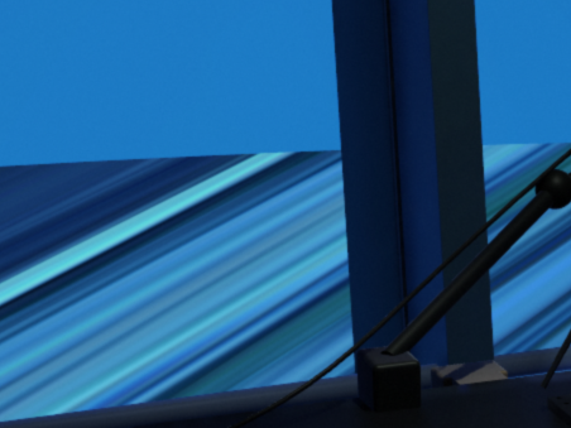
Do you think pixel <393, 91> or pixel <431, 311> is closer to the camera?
pixel <431, 311>
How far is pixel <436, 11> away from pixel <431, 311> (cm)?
61
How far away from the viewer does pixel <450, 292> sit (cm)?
445
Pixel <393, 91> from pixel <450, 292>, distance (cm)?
70
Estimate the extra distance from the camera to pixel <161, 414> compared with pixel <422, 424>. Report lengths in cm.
67
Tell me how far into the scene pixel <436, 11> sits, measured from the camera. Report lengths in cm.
491
